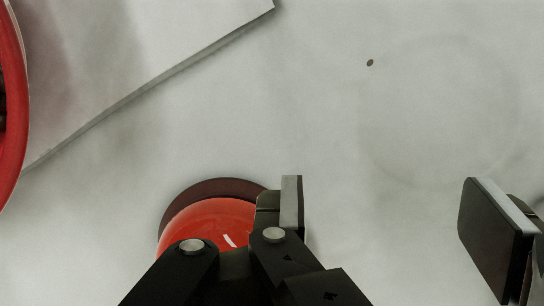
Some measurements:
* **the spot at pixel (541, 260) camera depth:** 4 inches
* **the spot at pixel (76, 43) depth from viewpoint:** 9 inches
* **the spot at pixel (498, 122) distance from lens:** 9 inches
